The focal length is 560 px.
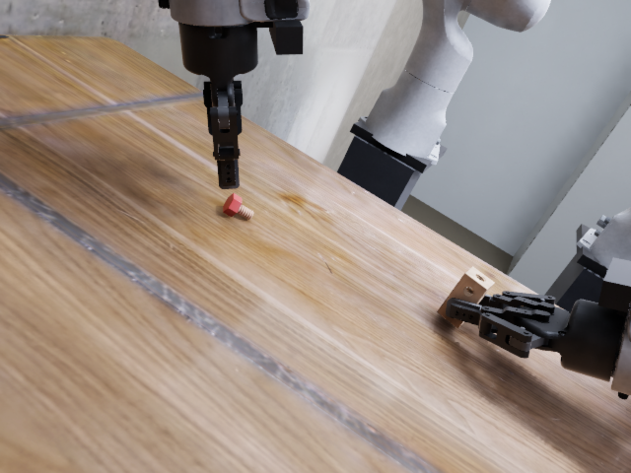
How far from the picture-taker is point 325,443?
1.413 feet

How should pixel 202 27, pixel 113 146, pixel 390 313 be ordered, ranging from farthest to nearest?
1. pixel 113 146
2. pixel 390 313
3. pixel 202 27

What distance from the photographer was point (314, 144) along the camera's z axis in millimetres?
2196

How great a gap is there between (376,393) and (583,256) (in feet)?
2.269

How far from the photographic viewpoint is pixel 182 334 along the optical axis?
1.528 feet

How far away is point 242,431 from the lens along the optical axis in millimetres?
409

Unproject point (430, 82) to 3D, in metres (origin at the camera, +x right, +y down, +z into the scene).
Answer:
(0.216, -0.290, 1.049)

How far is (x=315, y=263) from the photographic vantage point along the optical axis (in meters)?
0.647

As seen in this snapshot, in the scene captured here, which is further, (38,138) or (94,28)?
(94,28)

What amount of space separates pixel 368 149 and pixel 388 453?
0.760m

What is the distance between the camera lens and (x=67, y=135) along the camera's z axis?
66.0 cm

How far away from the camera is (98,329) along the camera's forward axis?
1.420 feet

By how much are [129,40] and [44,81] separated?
0.345 metres

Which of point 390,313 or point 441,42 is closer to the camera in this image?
point 390,313

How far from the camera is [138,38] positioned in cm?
107.7

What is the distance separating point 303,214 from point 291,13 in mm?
285

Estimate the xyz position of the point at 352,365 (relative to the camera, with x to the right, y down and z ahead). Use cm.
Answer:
(3.5, 12.0, 52.2)
